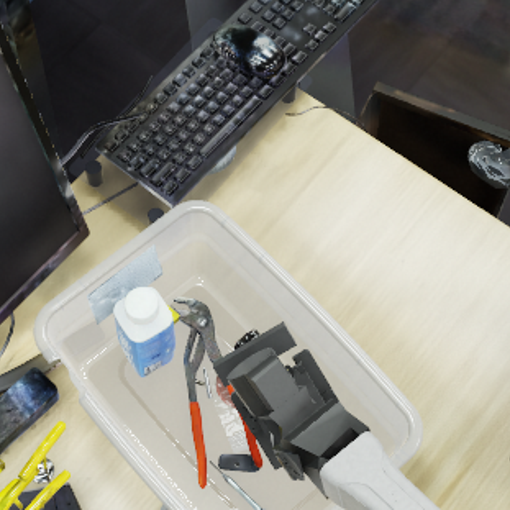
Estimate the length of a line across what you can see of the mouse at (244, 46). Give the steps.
Real size ≈ 10.7 cm
Edges: (215, 32), (285, 67)
Size in the image = √((285 - 215)² + (67 - 32)²) = 78 px
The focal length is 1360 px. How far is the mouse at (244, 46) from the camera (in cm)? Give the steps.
Depth = focal length × real size / size in the image = 1360 × 10.7 / 78 = 186.6 cm
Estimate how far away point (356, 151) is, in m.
1.817
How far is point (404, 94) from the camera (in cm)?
227.2
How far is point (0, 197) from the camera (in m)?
1.526
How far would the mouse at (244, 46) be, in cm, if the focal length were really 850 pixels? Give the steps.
Depth = focal length × real size / size in the image = 850 × 10.7 / 78 = 116.6 cm
